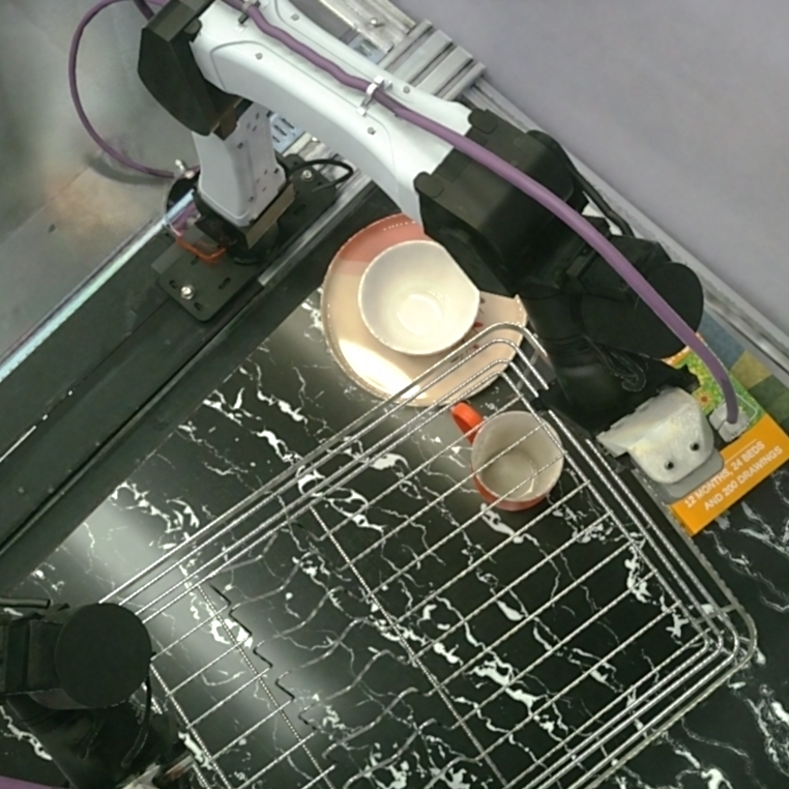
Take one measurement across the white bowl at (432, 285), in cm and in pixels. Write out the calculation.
Real span ≈ 11.8 cm
Edges: (378, 254), (452, 345)
Apparent span = √((452 - 378)² + (345 - 254)²) = 117 px
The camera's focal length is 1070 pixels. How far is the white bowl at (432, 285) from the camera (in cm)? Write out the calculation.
Distance = focal length · real span / apparent span = 1070 · 11.8 / 117 = 107.9 cm
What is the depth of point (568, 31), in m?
1.004
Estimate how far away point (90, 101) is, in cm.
114.8
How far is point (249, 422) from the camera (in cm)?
106.4
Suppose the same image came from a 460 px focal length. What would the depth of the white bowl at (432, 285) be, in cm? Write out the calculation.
Distance = focal length · real span / apparent span = 460 · 11.8 / 117 = 46.4 cm
